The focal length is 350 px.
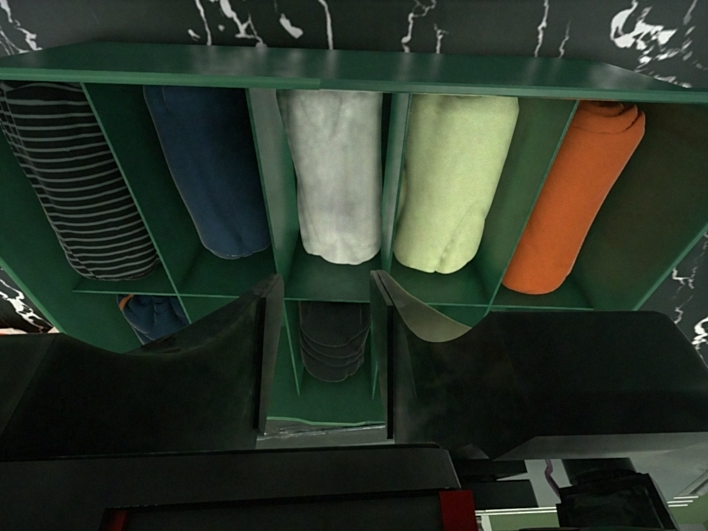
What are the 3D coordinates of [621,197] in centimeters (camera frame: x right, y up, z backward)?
(13.6, 3.5, -17.7)

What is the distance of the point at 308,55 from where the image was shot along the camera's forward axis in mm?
153

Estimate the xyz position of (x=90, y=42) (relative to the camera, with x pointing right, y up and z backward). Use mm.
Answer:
(-126, 107, -167)

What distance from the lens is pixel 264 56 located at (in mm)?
149

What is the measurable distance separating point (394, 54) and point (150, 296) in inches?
7.65

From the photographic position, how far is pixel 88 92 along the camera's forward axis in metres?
0.126

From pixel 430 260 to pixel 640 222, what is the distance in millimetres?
100

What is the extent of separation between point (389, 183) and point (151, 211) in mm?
118

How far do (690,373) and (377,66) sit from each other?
13.7 cm

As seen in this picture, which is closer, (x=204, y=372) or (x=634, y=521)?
(x=204, y=372)

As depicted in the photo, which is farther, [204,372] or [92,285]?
[92,285]

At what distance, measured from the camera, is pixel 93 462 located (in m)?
0.029

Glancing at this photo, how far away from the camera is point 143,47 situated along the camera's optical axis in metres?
0.159

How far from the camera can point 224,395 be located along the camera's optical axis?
0.086 metres

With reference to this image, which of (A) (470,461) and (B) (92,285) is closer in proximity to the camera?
(A) (470,461)

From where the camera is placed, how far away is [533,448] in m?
0.035

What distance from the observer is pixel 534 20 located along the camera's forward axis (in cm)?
16.4

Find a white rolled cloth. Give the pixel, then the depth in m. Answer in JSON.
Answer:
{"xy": [324, 140], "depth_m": 0.151}
